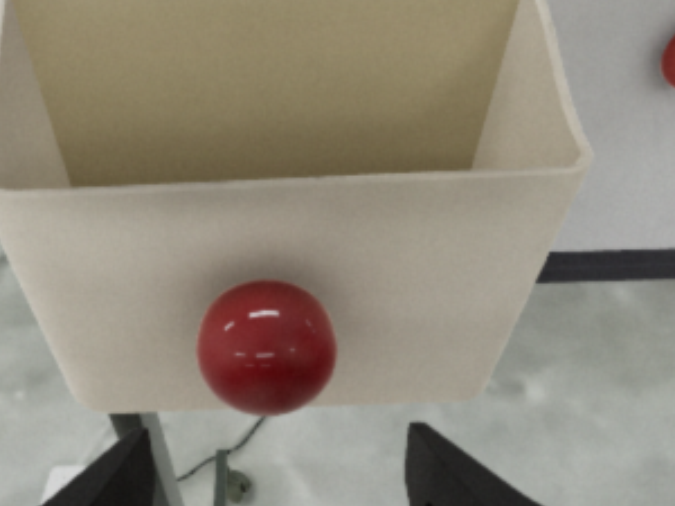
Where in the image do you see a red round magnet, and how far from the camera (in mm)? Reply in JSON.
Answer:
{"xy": [293, 347], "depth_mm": 109}

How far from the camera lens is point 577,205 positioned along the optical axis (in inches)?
10.29

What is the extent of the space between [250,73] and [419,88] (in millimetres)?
43

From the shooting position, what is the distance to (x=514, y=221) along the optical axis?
11.8 centimetres

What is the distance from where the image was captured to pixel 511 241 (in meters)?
0.122

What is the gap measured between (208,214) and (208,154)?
53 mm

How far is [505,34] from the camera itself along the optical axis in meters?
0.142

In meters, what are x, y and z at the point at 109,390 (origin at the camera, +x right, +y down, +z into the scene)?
(-0.062, 0.037, 0.145)

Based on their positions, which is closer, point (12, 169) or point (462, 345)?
point (12, 169)

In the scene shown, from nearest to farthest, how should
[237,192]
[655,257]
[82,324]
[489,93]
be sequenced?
[237,192] → [82,324] → [489,93] → [655,257]

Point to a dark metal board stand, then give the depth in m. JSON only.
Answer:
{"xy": [232, 489], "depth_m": 0.972}

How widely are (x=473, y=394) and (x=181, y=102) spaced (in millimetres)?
112

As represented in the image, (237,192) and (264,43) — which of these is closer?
(237,192)

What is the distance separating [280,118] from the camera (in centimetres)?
15.0

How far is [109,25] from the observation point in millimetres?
129

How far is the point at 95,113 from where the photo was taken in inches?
5.64

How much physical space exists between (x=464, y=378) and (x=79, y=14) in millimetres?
132

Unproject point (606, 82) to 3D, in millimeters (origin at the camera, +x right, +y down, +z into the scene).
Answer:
(94, -61, 221)

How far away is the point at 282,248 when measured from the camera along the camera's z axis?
0.116m
